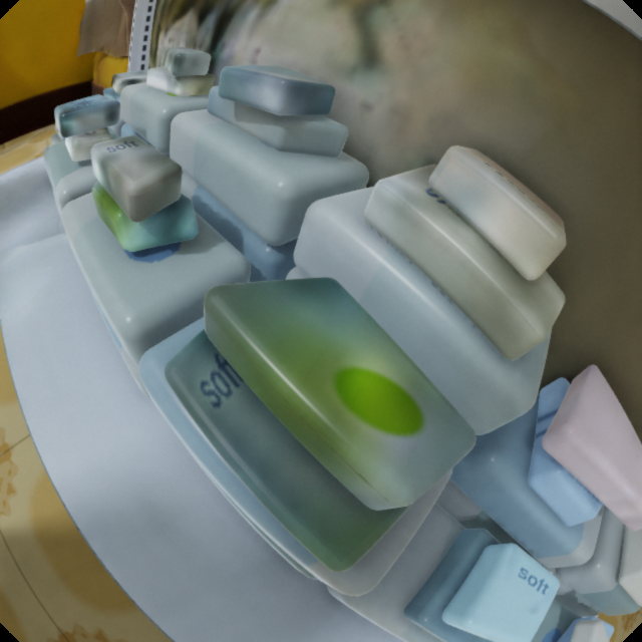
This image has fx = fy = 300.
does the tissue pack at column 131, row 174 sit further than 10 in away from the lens Nope.
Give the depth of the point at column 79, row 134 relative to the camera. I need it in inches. 7.3 in.
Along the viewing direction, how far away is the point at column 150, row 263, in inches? 6.3 in.
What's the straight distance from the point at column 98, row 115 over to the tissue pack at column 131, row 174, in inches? 6.6 in.
